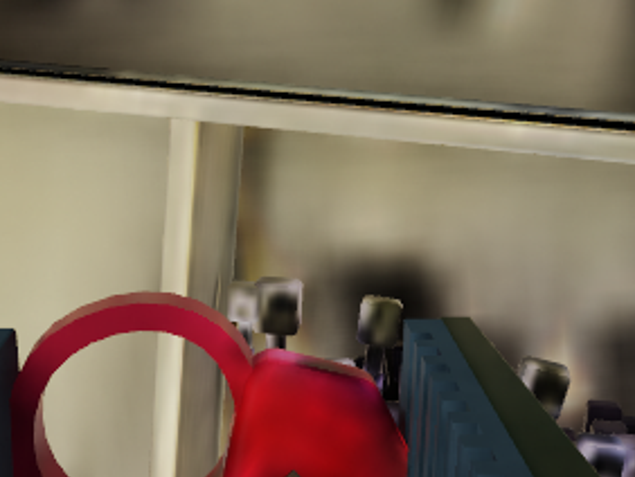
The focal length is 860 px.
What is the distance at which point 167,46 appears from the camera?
0.190 meters

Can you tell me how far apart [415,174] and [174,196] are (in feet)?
0.193

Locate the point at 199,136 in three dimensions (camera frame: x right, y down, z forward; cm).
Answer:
(-2.1, -1.8, 15.3)

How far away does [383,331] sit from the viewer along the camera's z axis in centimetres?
16.8

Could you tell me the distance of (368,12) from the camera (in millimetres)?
184

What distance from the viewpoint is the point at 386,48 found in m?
0.184

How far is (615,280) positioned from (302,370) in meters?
0.115

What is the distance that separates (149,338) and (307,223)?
0.047m

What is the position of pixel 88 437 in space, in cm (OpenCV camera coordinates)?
(-5.6, 4.9, 20.6)

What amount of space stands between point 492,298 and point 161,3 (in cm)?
9.7

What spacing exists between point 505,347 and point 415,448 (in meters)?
0.106

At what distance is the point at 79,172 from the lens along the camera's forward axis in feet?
0.644

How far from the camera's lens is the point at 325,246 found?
0.192 meters

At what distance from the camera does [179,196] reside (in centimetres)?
15.2

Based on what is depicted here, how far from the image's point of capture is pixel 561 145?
0.465 ft

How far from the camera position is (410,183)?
0.616 ft

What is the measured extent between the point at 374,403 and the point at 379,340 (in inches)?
3.06

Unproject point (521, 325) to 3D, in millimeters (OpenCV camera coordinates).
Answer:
(44, 19, 190)
